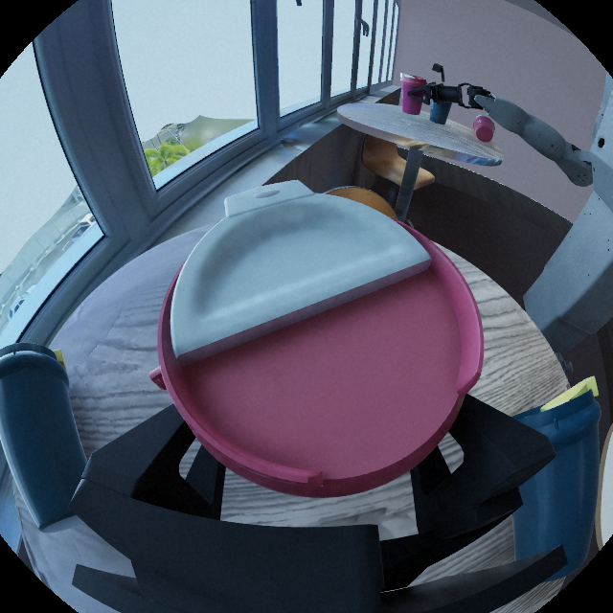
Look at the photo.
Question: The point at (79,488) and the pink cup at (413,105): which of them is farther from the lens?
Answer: The pink cup at (413,105)

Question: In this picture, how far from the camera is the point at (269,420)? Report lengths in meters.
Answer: 0.050 meters

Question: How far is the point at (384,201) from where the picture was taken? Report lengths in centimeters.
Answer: 65.1 centimeters

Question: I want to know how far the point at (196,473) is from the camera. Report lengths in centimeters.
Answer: 8.5 centimeters

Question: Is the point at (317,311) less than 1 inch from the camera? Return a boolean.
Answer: False

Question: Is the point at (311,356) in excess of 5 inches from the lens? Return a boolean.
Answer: False

